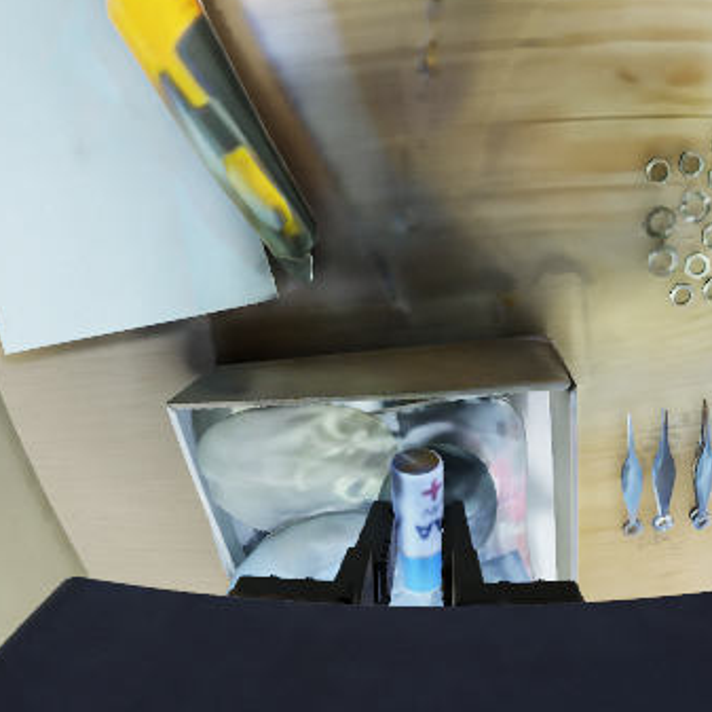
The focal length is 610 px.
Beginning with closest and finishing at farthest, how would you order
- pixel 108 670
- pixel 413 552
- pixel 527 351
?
pixel 108 670 → pixel 413 552 → pixel 527 351

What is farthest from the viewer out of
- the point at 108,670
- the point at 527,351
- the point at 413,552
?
the point at 527,351

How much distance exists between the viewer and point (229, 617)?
10.2 cm

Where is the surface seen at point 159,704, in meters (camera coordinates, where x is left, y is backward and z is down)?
(0.031, -0.079, 0.052)

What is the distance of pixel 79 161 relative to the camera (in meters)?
0.230

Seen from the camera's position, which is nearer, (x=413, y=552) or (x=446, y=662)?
(x=446, y=662)

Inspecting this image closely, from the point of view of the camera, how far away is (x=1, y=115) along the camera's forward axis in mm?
224

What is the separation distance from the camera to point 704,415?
241mm

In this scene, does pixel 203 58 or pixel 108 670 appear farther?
pixel 203 58

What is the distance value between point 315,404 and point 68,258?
0.439 feet

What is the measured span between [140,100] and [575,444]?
20.9 centimetres

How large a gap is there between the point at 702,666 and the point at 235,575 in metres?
0.206

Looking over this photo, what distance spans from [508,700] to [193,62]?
0.673ft

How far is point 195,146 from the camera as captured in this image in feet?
0.678

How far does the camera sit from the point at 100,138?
22.5cm

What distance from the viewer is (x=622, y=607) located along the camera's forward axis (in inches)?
3.76

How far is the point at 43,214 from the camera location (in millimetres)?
242

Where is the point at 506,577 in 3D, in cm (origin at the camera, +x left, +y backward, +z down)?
(-5.5, -21.6, 8.5)

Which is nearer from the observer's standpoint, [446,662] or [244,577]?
[446,662]

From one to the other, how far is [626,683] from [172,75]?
0.710 ft

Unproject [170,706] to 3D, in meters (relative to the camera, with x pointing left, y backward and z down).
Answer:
(0.029, -0.078, 0.052)

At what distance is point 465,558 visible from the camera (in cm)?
13.8

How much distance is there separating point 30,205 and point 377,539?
0.680 ft
